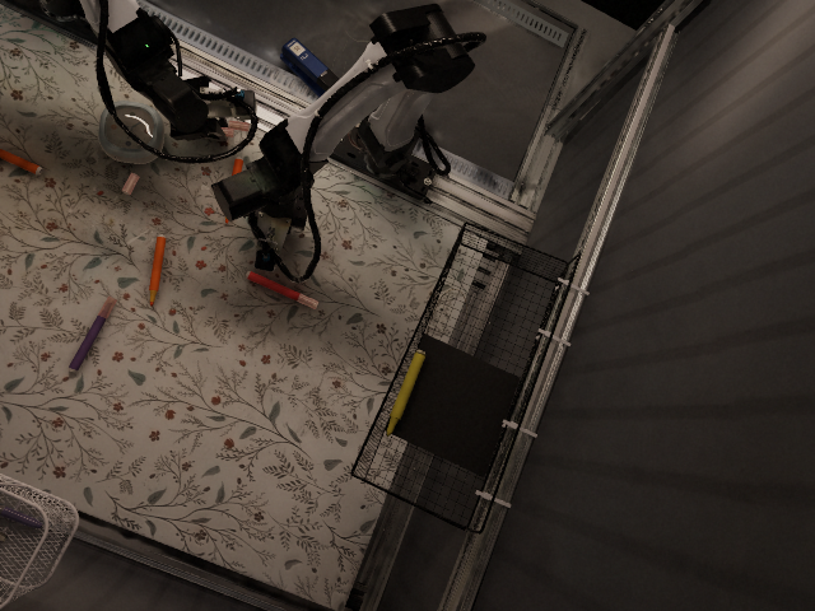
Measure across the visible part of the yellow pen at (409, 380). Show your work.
Real size ~ 12.1 cm
Edge pixels: (387, 436), (422, 350)
Size in the image = sqrt((422 - 387)**2 + (436 - 350)**2) = 93 px
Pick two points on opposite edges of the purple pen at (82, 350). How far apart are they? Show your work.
Real size ~ 9.7 cm
Edge pixels: (71, 371), (102, 317)
Size in the image = sqrt((102 - 71)**2 + (371 - 317)**2) = 62 px
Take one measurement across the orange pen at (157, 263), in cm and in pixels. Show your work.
Real size ~ 12.3 cm
Edge pixels: (151, 306), (162, 234)
Size in the image = sqrt((162 - 151)**2 + (306 - 234)**2) = 73 px
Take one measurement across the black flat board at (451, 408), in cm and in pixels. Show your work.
Real size ~ 13.9 cm
Edge pixels: (431, 452), (476, 357)
Size in the image = sqrt((476 - 431)**2 + (452 - 357)**2) = 105 px
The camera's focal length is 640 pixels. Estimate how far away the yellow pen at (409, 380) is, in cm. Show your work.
Depth = focal length * real size / size in the image = 640 * 12.1 / 93 = 83.3 cm
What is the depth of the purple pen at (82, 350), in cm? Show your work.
Depth = focal length * real size / size in the image = 640 * 9.7 / 62 = 100.1 cm
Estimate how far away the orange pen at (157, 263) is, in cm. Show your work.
Depth = focal length * real size / size in the image = 640 * 12.3 / 73 = 107.8 cm
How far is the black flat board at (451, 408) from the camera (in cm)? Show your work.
Depth = focal length * real size / size in the image = 640 * 13.9 / 105 = 84.7 cm
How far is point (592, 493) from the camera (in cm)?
59.0
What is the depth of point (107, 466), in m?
1.016
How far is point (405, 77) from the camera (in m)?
0.770
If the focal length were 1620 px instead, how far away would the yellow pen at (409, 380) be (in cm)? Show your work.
Depth = focal length * real size / size in the image = 1620 * 12.1 / 93 = 210.8 cm
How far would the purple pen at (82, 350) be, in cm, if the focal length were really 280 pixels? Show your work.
Depth = focal length * real size / size in the image = 280 * 9.7 / 62 = 43.8 cm
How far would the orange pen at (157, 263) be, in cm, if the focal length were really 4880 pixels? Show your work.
Depth = focal length * real size / size in the image = 4880 * 12.3 / 73 = 822.2 cm
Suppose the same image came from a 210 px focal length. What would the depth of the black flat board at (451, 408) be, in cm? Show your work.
Depth = focal length * real size / size in the image = 210 * 13.9 / 105 = 27.8 cm
